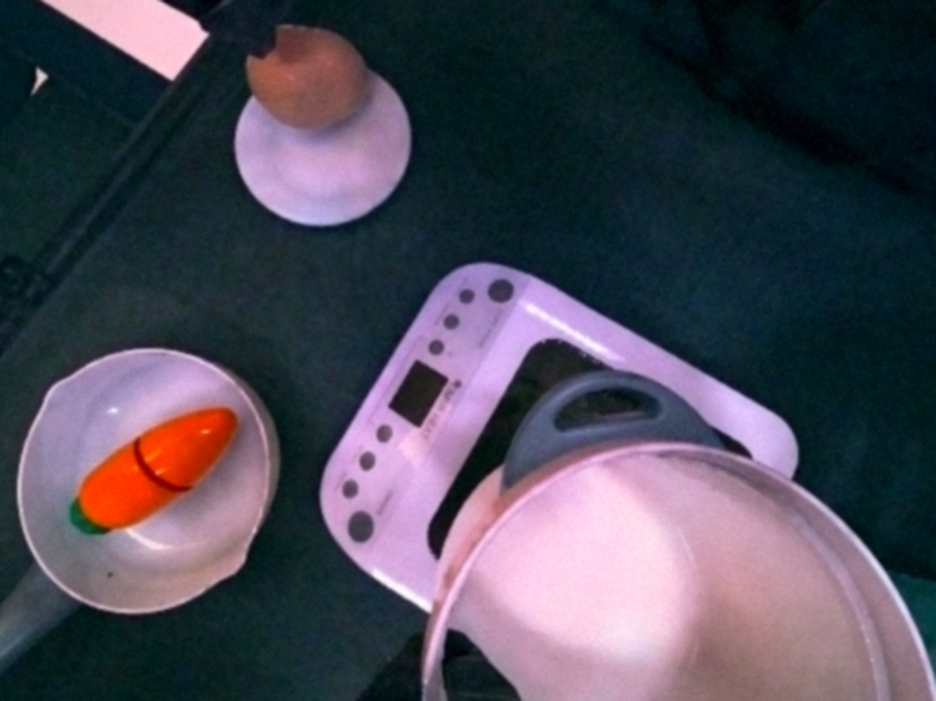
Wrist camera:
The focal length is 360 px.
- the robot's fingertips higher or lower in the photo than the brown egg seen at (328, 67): Lower
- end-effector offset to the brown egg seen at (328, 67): Left 0.054 m, up 0.207 m, forward 0.092 m
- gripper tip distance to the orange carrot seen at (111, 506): 0.154 m
